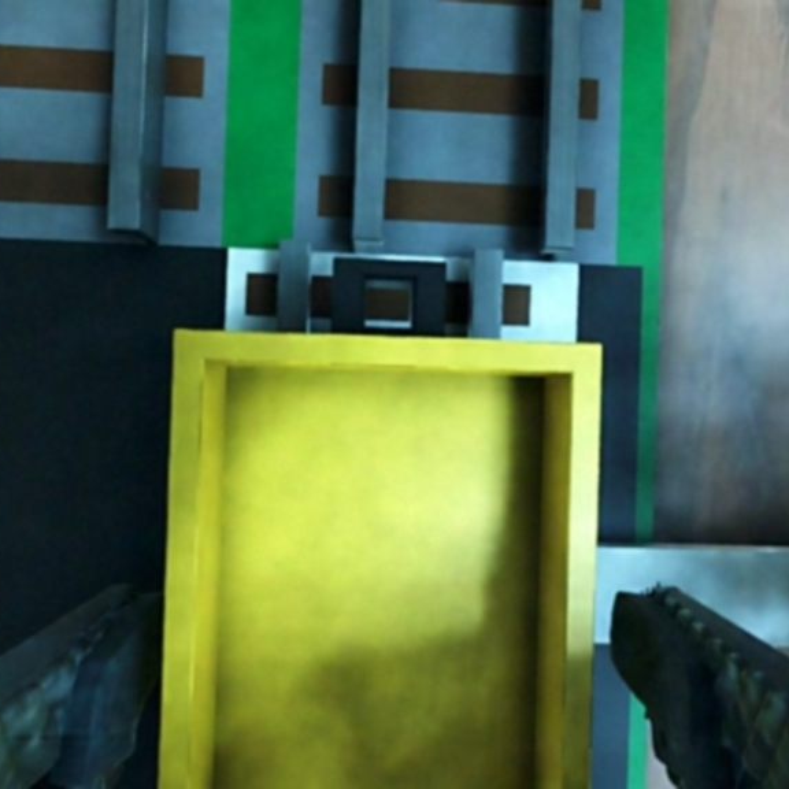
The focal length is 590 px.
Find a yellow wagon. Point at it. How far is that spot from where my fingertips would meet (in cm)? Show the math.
Where the fingertips would meet: pixel (393, 625), depth: about 9.6 cm
Yellow wagon: pixel (434, 644), depth: about 8.8 cm
Ahead = object depth - fingertip depth = 8.8 - 9.6 = -0.8 cm
Right of the fingertips: about 0.6 cm
Down from the fingertips: about 0.0 cm
Distance = sqrt(ahead^2 + right^2 + down^2) = sqrt((-0.8)^2 + 0.6^2 + 0.0^2) = 1.0 cm
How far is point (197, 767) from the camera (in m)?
0.079
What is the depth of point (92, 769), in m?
0.071
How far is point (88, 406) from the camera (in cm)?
12.3
